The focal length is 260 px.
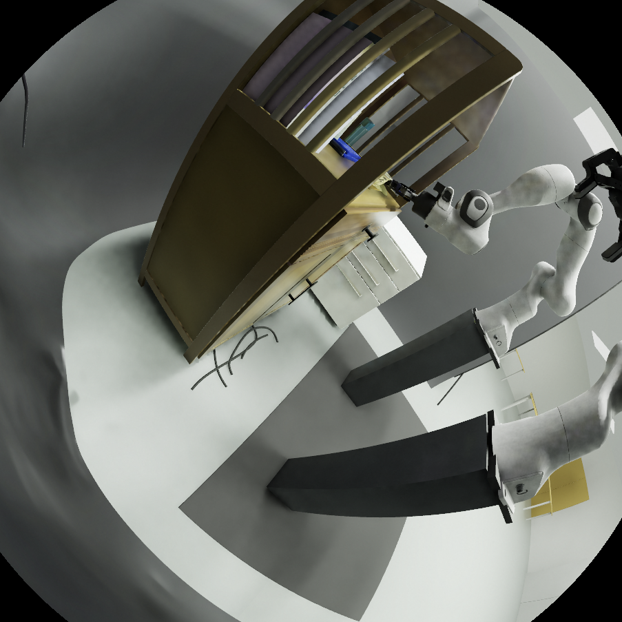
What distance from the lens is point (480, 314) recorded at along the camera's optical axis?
0.816 meters

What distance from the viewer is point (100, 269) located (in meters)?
0.680

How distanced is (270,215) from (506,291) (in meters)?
1.721

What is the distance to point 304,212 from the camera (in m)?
0.402

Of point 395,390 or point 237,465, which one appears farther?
point 395,390

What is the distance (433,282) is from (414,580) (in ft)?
6.345

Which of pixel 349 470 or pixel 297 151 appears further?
pixel 349 470

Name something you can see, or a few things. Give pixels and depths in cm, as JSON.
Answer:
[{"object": "wooden drawer", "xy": [350, 220], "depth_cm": 44.5}, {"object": "wooden cabinet door", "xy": [292, 274], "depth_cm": 58.0}]

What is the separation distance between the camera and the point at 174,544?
0.425 metres

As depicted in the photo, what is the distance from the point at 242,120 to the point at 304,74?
0.145 metres

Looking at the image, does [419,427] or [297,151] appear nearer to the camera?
[297,151]

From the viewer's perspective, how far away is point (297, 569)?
1.874 ft

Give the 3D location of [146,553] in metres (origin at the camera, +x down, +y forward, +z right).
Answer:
(0.612, 0.344, -0.415)

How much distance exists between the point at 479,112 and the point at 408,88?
3.551ft

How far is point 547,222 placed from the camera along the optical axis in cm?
110.2

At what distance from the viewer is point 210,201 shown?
0.492 metres

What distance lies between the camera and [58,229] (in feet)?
1.795

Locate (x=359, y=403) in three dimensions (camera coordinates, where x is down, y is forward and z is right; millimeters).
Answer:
(448, 1181, 237)
